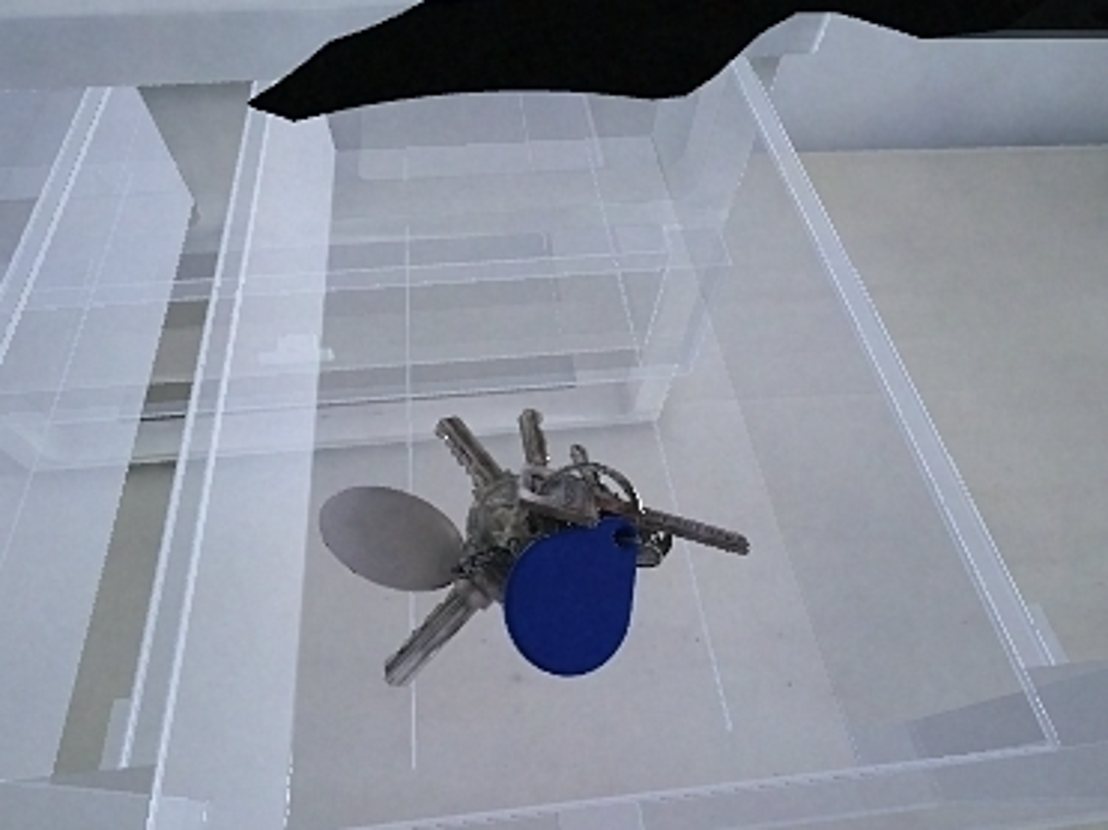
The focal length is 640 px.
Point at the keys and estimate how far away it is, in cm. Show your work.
Position in the image: (527, 523)
Endpoints: (436, 426), (603, 663)
Size in pixels = sqrt((603 - 436)^2 + (663 - 426)^2) = 290 px
True size: about 7.7 cm
Depth = focal length * true size / size in pixels = 640 * 7.7 / 290 = 17.0 cm
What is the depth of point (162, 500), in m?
0.345
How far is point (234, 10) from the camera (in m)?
0.155
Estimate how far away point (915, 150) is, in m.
0.513
